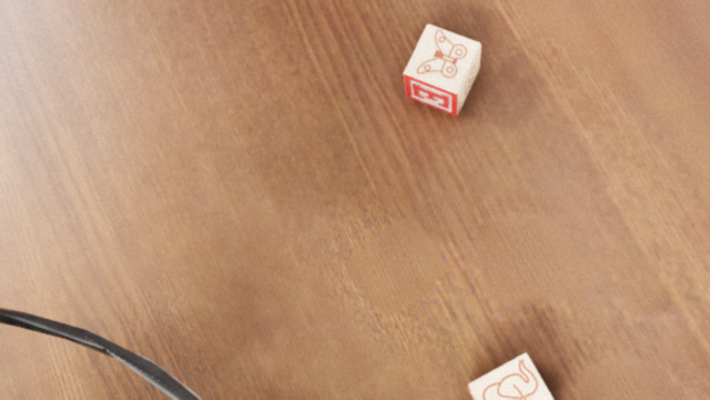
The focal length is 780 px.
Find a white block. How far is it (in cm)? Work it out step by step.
Location: (444, 61)
Opposite edges: (428, 104), (455, 34)
Apparent span = sqrt((455 - 428)^2 + (104 - 34)^2) = 75 px
Real span: about 4.0 cm
Distance from the camera = focal length * real span / apparent span = 780 * 4.0 / 75 = 41.6 cm
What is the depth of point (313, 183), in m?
0.408
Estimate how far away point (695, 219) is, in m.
0.380
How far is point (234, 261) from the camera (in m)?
0.402
